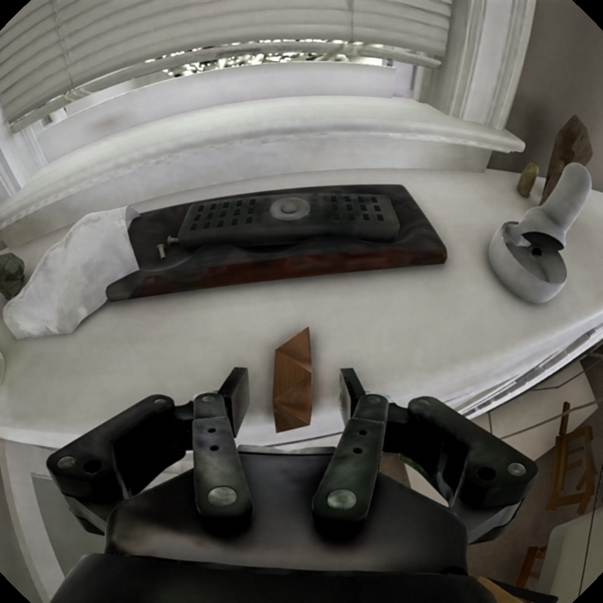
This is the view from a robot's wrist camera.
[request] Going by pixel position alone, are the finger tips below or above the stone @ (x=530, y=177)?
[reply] below
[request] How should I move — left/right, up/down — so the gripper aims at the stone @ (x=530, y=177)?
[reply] 34.8cm to the right, then 21.2cm up
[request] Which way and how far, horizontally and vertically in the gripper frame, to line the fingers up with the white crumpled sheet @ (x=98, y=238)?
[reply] 16.9cm to the left, then 9.3cm up
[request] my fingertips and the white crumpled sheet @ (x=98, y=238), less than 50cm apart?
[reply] yes
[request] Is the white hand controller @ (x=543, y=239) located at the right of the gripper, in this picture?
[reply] yes
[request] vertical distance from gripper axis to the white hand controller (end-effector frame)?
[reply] 9.9cm up
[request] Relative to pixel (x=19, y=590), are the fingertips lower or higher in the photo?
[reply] higher
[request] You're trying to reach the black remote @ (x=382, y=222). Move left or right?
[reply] right
